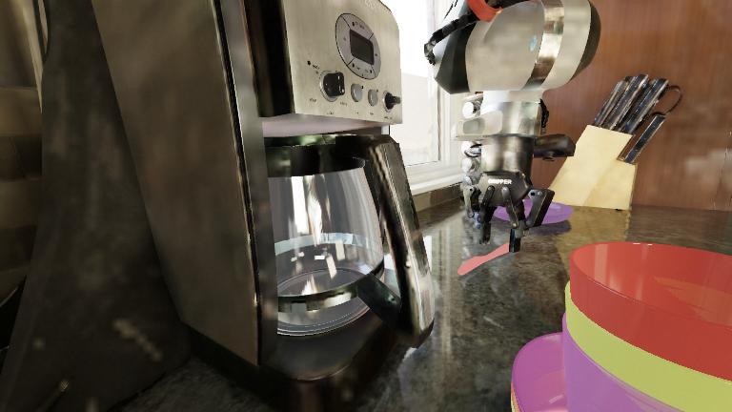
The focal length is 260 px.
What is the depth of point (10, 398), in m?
0.19
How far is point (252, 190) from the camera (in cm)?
16.5
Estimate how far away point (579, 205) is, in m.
0.70
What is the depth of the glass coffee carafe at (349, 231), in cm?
23.2
